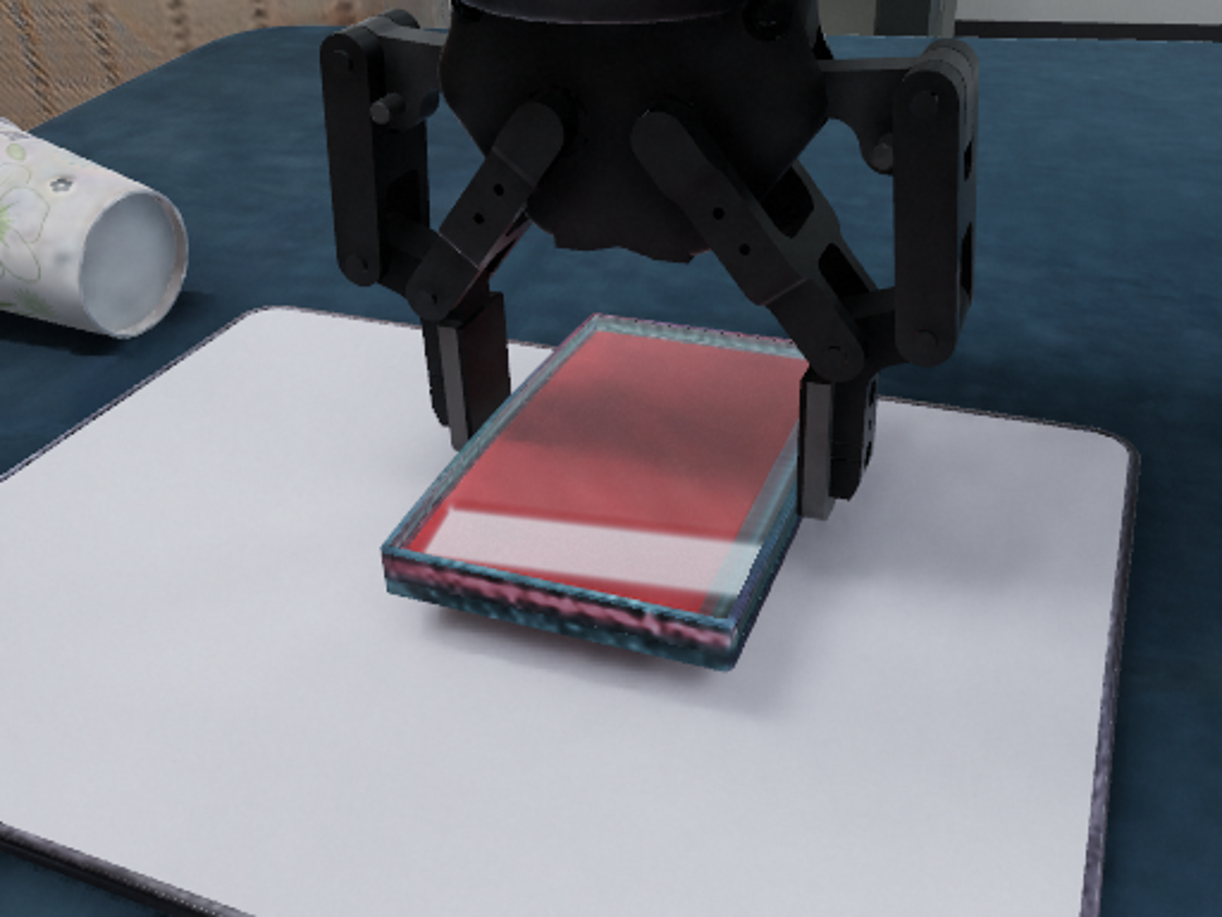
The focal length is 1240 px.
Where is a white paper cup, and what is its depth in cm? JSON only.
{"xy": [63, 237], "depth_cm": 40.2}
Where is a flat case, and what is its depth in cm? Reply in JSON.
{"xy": [569, 476], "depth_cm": 29.2}
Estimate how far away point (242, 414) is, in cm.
37.3
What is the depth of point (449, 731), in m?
0.257
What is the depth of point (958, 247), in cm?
23.9
